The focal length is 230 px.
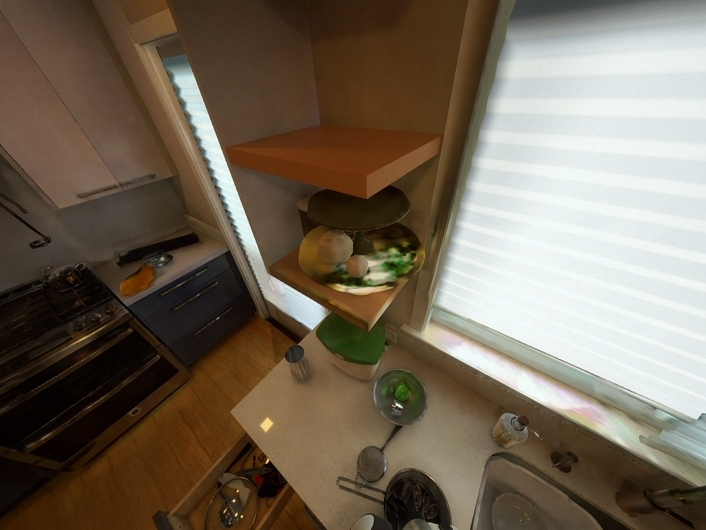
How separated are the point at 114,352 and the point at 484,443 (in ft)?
6.51

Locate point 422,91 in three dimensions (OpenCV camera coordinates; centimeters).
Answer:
(15.2, -38.1, 50.8)

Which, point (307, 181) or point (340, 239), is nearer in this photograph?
point (307, 181)

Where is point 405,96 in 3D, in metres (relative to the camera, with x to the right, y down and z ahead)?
(0.121, -0.387, 0.533)

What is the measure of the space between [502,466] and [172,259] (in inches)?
86.67

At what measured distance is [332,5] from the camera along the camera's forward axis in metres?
0.52

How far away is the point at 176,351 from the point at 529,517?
2.21 metres

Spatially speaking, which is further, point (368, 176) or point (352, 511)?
point (352, 511)

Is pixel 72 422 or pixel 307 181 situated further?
pixel 72 422

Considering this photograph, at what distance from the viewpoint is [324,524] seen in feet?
2.18

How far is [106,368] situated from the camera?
1393mm

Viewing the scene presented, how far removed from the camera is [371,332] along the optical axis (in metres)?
0.89

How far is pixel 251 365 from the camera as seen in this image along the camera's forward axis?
200.8 cm

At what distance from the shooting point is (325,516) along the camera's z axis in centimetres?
67.7

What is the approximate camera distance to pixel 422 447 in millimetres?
791

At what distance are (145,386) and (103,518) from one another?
2.203ft

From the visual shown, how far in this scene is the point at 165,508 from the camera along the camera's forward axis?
53.21 inches
